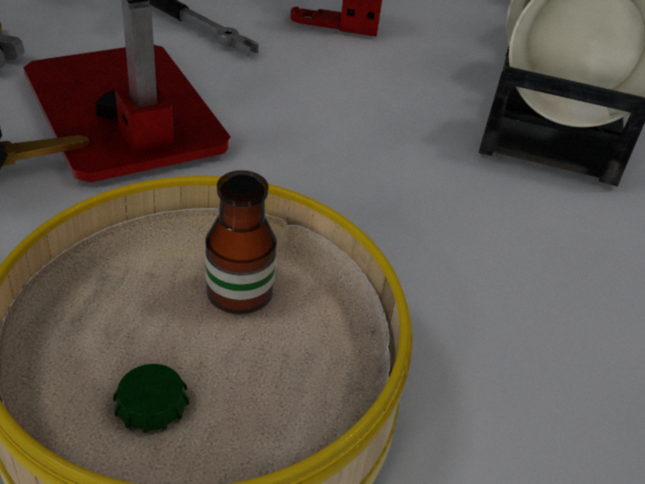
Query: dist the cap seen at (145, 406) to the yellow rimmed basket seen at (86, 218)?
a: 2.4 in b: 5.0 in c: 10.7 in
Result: b
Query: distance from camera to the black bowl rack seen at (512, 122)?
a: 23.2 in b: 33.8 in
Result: a
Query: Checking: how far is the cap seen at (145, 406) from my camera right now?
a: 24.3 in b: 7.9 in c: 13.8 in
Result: c
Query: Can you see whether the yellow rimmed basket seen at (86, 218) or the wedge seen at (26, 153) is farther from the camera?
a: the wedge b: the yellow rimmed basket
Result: a
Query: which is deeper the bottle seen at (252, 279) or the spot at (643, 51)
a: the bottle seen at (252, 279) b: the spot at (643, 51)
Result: b
